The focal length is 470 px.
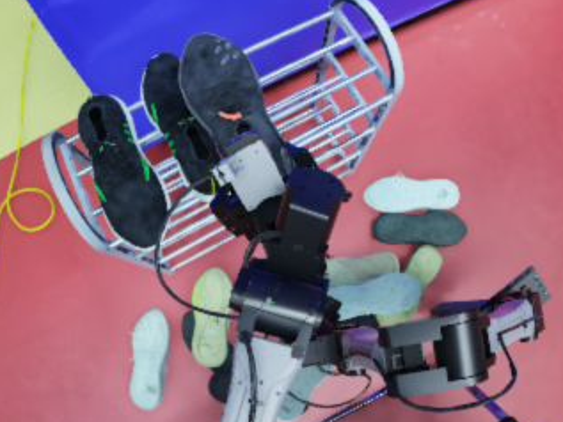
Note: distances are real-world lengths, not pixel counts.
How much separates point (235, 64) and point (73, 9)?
0.903ft

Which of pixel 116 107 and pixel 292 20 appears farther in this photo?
pixel 292 20

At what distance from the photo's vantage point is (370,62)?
2.728 feet

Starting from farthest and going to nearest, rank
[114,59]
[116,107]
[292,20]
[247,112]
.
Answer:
[292,20], [114,59], [116,107], [247,112]

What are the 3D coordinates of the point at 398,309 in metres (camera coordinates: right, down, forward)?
(0.285, 0.251, 1.143)

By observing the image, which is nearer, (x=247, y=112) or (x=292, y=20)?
(x=247, y=112)

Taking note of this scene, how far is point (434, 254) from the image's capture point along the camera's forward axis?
1.206 m

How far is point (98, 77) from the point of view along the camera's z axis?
32.18 inches

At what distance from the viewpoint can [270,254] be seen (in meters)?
0.454

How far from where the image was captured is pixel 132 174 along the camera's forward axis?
27.71 inches

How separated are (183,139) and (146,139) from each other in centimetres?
10.8

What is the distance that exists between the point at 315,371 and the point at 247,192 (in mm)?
765

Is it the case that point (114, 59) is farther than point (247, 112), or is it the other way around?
point (114, 59)

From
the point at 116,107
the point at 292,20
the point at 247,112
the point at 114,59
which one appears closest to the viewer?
the point at 247,112

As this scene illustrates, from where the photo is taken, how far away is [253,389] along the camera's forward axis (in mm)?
390

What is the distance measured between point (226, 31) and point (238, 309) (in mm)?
650

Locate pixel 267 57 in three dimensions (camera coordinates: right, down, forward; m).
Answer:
(-0.038, -0.367, 1.096)

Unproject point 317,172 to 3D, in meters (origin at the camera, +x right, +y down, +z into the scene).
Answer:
(0.035, -0.038, 0.464)

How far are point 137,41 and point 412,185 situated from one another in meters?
0.818

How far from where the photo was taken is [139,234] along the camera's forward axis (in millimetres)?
707

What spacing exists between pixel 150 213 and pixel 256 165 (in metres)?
0.266

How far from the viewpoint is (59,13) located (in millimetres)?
621

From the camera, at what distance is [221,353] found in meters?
1.130
